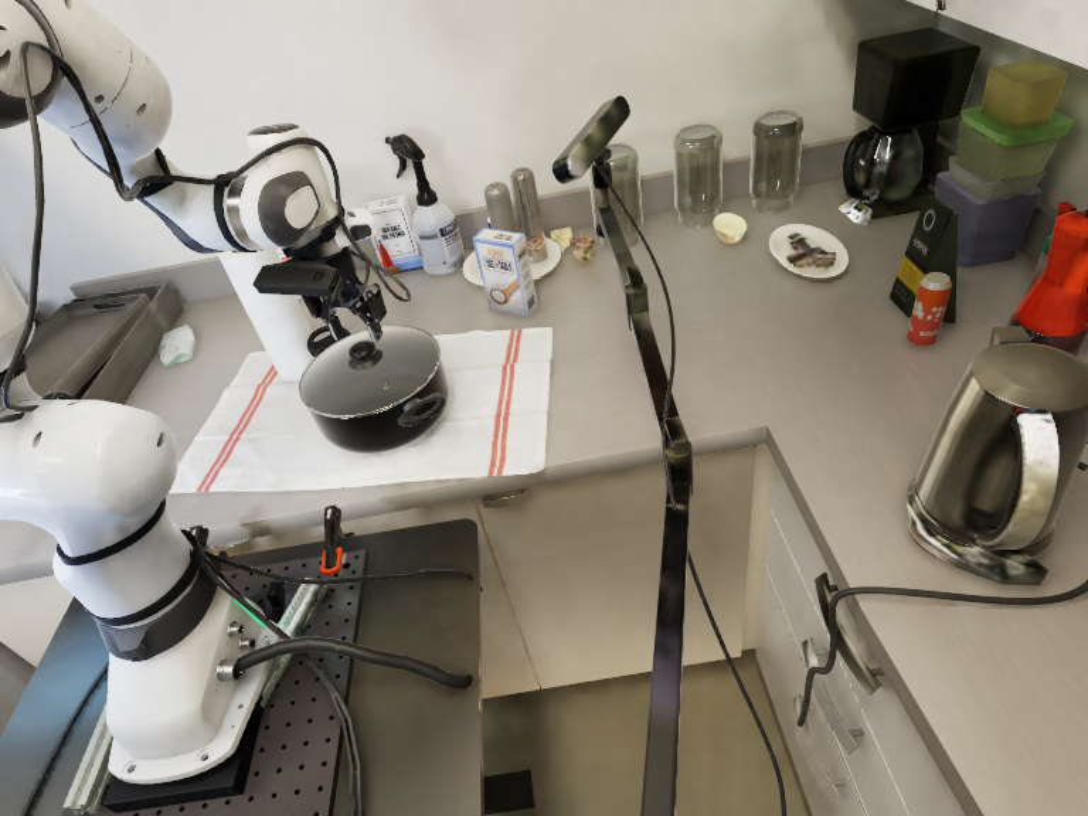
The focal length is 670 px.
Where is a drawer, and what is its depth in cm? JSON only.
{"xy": [879, 777], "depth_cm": 90.3}
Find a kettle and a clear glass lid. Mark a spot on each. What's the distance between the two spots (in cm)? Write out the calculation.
Kettle: at (1009, 427), depth ≈ 69.6 cm
Clear glass lid: at (369, 386), depth ≈ 108.8 cm
Difference in the image plane ≈ 77.2 cm
Depth difference = 108.8 − 69.6 = 39.2 cm
Total distance = √(difference in the image plane² + depth difference²) = √(77.2² + 39.2²) = 86.6 cm
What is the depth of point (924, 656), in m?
0.748
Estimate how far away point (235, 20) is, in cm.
131.0
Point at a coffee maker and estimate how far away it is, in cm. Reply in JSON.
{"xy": [915, 65], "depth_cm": 125.6}
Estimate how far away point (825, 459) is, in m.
0.979
